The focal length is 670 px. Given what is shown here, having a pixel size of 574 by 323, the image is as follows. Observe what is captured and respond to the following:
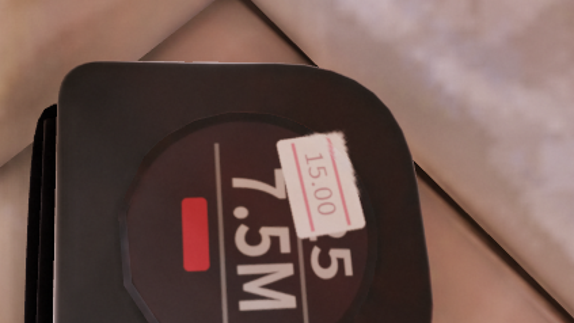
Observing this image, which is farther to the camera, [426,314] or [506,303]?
[506,303]

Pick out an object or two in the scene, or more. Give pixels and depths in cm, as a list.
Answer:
- black tape measure (177, 276): 13.1 cm

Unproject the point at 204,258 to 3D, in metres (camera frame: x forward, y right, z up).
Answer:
(0.133, -0.017, -0.020)

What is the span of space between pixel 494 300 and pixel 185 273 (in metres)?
0.094

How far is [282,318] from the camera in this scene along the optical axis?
13.2 cm

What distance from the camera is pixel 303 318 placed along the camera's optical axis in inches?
5.22

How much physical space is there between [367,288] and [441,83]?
0.051 m

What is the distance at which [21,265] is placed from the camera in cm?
16.5

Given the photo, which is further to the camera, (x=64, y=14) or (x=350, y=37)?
(x=350, y=37)

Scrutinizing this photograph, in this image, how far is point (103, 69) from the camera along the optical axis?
5.66 inches

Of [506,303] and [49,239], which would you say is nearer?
[49,239]

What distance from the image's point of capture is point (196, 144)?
0.141 meters

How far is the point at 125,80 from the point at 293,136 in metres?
0.038

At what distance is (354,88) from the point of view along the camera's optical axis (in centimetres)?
15.2

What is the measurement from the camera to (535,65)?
0.415 feet

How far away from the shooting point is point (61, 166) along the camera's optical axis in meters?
0.136

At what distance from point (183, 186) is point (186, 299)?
0.076 ft

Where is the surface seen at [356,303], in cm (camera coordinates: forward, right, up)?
(13.5, 1.4, -2.9)
